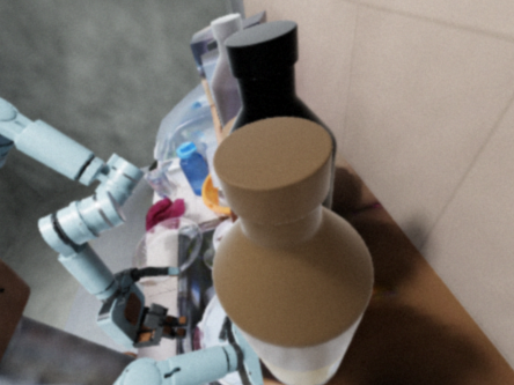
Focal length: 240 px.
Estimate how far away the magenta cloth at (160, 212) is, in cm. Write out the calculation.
Physical size ≈ 17.1 cm
Endpoints: (145, 219), (183, 203)
Size in pixels = √((183 - 145)² + (219 - 203)²) = 41 px
Distance from the camera = focal length · physical size / size in pixels = 240 · 17.1 / 41 = 100.1 cm
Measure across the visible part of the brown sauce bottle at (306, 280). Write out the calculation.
Physical size ≈ 6.9 cm
Endpoints: (239, 332), (362, 238)
Size in pixels = √((362 - 239)² + (332 - 238)²) = 155 px
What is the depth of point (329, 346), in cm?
10.0
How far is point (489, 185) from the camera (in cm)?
17.3
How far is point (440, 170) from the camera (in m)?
0.21
